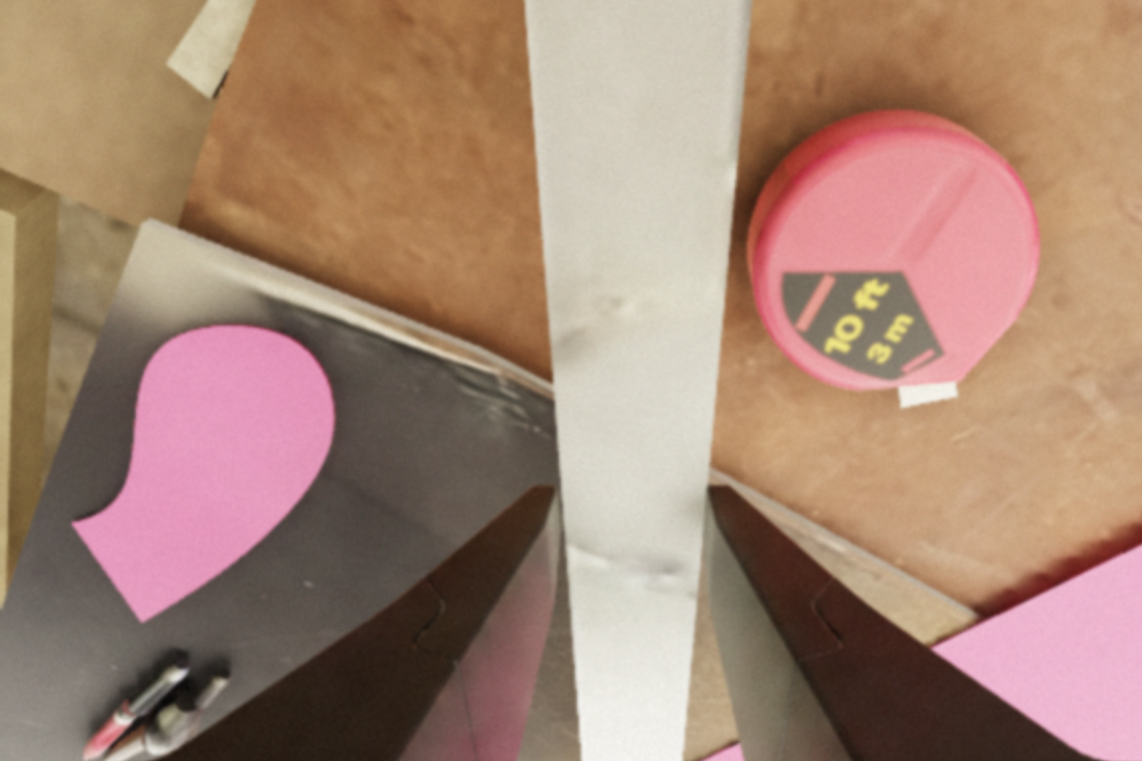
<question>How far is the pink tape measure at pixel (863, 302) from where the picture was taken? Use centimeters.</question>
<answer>approx. 16.1 centimeters</answer>
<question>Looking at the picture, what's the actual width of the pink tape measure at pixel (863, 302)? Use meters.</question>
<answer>approx. 0.057 meters</answer>
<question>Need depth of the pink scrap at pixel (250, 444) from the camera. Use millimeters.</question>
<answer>approx. 199 millimeters</answer>
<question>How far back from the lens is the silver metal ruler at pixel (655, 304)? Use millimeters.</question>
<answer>approx. 109 millimeters</answer>
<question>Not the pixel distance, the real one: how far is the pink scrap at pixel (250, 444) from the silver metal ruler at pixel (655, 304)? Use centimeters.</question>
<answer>approx. 13.6 centimeters</answer>
